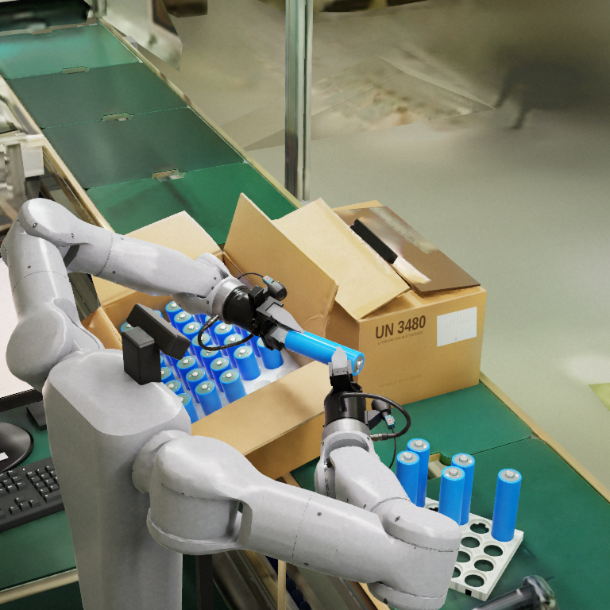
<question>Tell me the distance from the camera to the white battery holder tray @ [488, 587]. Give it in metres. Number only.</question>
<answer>1.96</answer>
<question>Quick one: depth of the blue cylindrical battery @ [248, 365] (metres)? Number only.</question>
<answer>2.29</answer>
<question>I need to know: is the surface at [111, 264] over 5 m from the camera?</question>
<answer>No.</answer>
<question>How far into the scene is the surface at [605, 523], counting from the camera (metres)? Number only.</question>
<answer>2.13</answer>
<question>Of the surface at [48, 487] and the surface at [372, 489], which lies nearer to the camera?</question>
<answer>surface at [372, 489]</answer>
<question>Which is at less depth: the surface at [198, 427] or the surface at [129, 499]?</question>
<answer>surface at [129, 499]</answer>
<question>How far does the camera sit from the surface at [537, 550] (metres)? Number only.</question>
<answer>2.06</answer>
